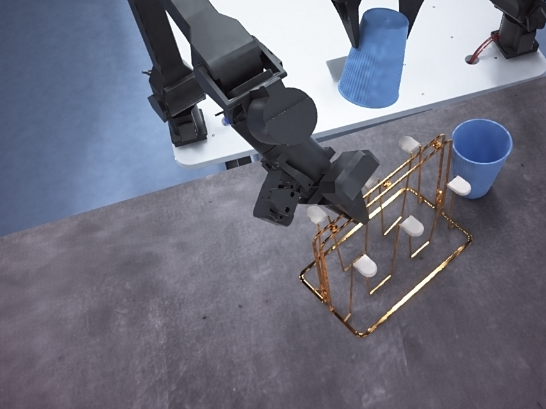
Would you say the gold cup rack seen at 413,223 sits under 51 in away from the camera? Answer: Yes
What is the distance between the camera and the blue cup seen at 374,81? Answer: Looks like 30.7 in.
What's the depth of the spot at pixel 341,293 in this frame? Answer: Maybe 34.6 in.
How far back from the lens is the spot at pixel 451,290? Answer: About 33.9 in from the camera.
The spot at pixel 212,13 or the spot at pixel 185,296: which one is farther away from the camera? Answer: The spot at pixel 185,296 lies farther out.
